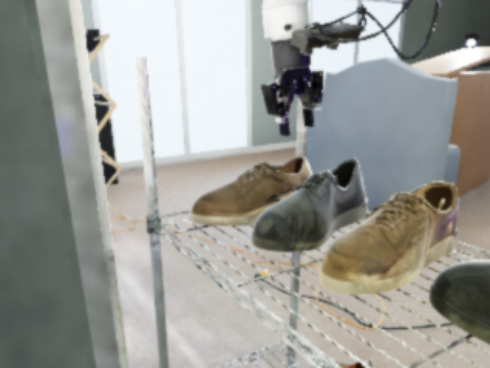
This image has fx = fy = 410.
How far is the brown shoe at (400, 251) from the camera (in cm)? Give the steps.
Actual size ≈ 10.9 cm
Opposite edges: (371, 212), (418, 276)
Size in the image = √((418 − 371)² + (276 − 212)²) = 79 px
Distance from the camera = focal length × actual size ÷ size in the image = 410 × 10.9 ÷ 79 = 56.6 cm
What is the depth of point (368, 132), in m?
2.348
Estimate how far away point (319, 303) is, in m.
1.600
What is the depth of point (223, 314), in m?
1.558
